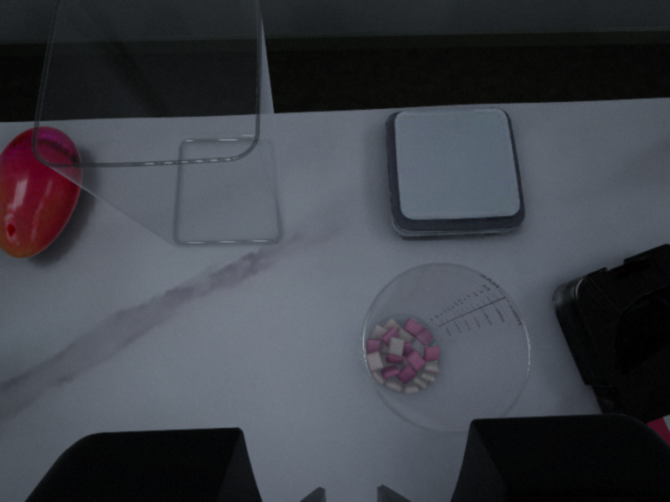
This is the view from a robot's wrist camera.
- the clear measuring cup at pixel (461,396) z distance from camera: 27 centimetres
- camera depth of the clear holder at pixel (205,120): 39 centimetres
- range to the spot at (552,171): 40 centimetres
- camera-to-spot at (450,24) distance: 121 centimetres
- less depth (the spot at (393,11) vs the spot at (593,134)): The spot at (593,134)
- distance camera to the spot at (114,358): 36 centimetres
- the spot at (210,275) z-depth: 38 centimetres
